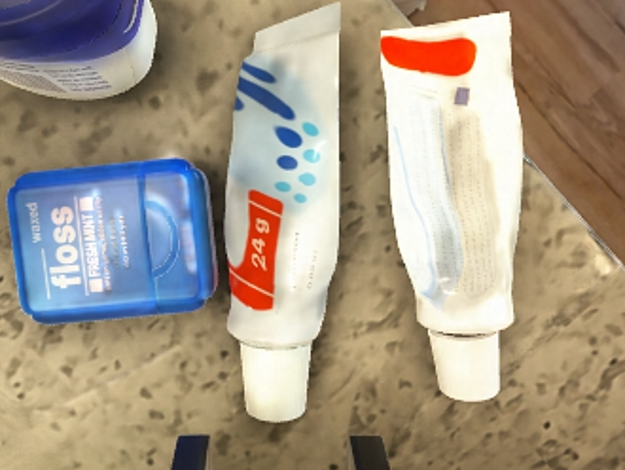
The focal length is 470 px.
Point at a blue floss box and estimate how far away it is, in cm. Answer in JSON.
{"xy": [116, 235], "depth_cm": 12.1}
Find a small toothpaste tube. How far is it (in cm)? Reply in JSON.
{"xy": [275, 277], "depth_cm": 11.8}
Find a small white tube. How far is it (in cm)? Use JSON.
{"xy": [457, 67], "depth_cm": 12.8}
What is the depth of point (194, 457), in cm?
9.6
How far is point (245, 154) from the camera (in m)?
0.121
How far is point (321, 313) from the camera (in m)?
0.120
